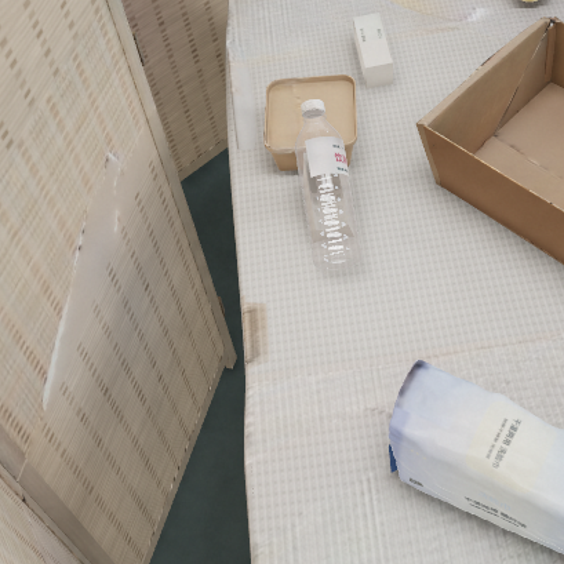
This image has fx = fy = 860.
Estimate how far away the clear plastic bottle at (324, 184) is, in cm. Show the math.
Real size ≈ 19.3 cm
Edge pixels: (312, 110), (339, 270)
Size in pixels = √((339 - 312)² + (270 - 110)²) = 162 px
Depth = focal length · real size / size in pixels = 860 · 19.3 / 162 = 102.5 cm
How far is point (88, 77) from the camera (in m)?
1.06
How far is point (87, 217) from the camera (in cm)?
111.6
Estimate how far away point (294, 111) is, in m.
1.12
